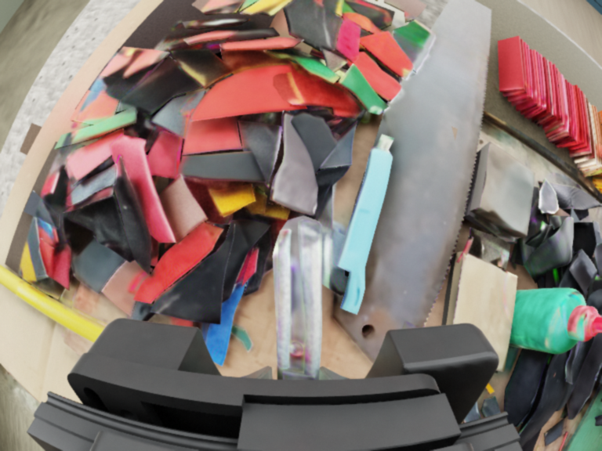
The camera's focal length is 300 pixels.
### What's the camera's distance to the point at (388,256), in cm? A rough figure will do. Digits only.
22

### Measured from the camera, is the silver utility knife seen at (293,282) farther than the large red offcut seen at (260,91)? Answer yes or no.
no

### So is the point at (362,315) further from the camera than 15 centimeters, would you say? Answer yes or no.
yes

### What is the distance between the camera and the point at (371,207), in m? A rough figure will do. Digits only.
0.22

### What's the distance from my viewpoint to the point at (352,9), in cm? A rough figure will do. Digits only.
23

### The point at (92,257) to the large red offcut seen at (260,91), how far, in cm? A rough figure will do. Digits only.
19

